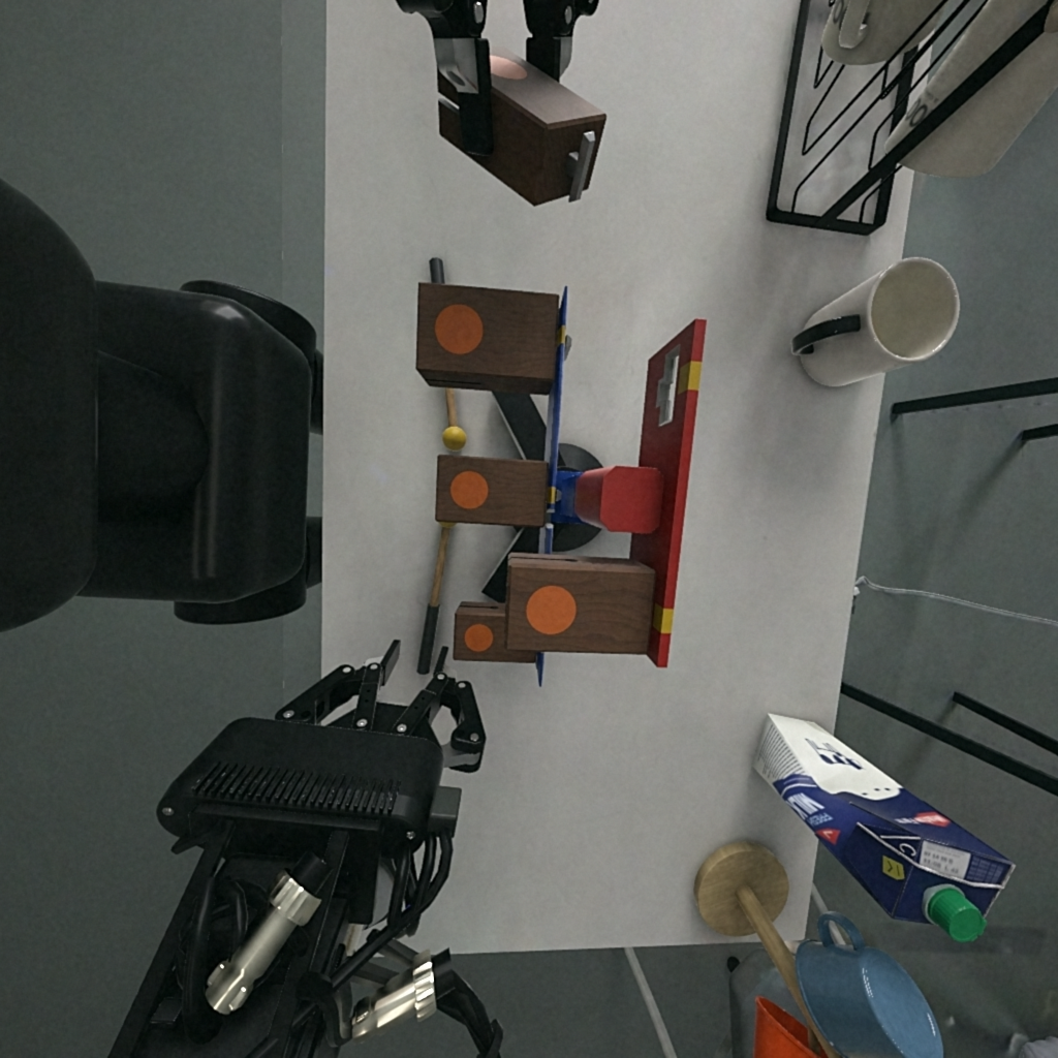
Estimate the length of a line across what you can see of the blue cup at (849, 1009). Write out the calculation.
Physical size ~ 8.8 cm
Endpoints: (820, 1032), (903, 969)
Apparent size = sqrt((903 - 820)**2 + (1032 - 969)**2) = 104 px
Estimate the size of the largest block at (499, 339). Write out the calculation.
Physical size ~ 9.2 cm
Endpoints: (416, 333), (556, 344)
Apparent size = sqrt((556 - 416)**2 + (344 - 333)**2) = 140 px
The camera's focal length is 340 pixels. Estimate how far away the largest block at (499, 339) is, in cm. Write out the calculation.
Depth = focal length * physical size / apparent size = 340 * 9.2 / 140 = 22.3 cm
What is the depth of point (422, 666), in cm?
35.9
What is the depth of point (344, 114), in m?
0.321
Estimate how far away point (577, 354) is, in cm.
35.5
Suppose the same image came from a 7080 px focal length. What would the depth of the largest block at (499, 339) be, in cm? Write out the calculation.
Depth = focal length * physical size / apparent size = 7080 * 9.2 / 140 = 465.3 cm
